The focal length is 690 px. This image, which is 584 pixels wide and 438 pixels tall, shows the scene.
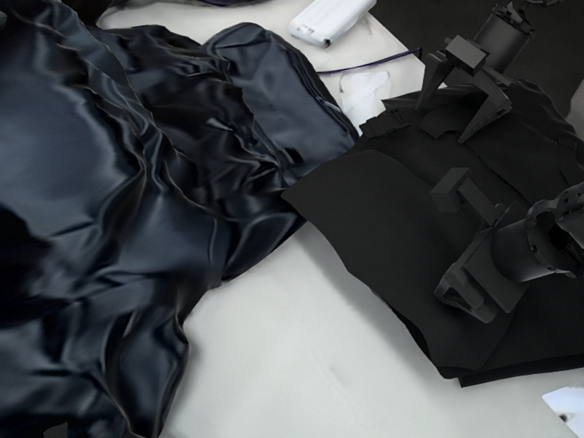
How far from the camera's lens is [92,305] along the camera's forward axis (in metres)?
0.684

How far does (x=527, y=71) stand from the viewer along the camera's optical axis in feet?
7.122

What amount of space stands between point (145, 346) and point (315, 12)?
0.623 meters

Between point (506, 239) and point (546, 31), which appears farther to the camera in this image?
point (546, 31)

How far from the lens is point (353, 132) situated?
38.48 inches

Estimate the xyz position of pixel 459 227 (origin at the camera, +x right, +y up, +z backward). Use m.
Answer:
(0.198, -0.010, -0.814)

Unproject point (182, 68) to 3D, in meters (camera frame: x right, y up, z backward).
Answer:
(-0.150, 0.208, -0.949)

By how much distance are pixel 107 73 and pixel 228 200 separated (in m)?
0.212

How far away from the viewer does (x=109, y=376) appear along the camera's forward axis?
696 mm

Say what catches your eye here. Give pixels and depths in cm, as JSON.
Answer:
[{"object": "dark cord", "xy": [338, 71], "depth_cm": 106.8}]

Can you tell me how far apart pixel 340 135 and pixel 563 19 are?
168.7cm

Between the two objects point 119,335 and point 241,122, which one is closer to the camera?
point 119,335

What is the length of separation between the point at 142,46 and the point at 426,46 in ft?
4.579

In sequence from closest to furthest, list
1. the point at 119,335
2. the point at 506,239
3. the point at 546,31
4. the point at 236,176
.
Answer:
1. the point at 506,239
2. the point at 119,335
3. the point at 236,176
4. the point at 546,31

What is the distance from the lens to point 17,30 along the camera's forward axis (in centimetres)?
76.2

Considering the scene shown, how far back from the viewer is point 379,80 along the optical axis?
42.07 inches

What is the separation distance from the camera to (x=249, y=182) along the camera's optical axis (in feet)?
2.904

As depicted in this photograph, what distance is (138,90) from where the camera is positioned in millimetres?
946
